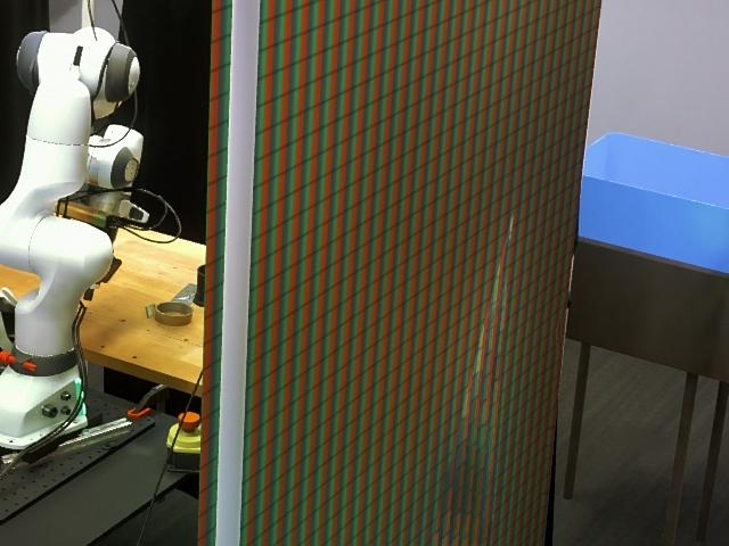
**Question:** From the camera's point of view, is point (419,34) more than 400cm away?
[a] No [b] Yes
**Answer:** a

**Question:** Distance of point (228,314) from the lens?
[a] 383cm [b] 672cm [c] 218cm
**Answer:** c

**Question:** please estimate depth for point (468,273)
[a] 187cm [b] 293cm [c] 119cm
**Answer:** b

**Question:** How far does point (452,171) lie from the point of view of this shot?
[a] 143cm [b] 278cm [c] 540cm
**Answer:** b

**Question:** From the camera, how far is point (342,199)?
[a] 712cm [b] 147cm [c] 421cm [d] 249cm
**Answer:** d

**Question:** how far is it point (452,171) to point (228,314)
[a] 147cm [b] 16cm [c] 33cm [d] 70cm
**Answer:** d

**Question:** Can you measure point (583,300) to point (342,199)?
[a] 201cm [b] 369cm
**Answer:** a

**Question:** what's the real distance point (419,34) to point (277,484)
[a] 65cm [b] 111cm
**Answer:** a

